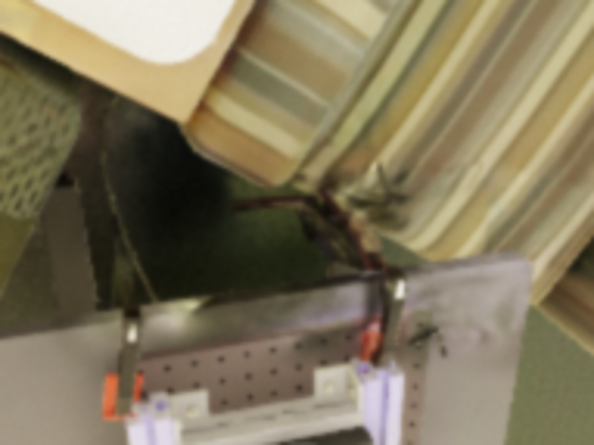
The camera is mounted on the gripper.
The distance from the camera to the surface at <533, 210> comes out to 1056 mm.
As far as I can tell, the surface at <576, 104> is 1001 mm from the camera.
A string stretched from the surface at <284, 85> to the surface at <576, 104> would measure 518 mm.
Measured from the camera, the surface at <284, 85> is 670 mm away.
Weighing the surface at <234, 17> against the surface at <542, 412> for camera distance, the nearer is the surface at <234, 17>.
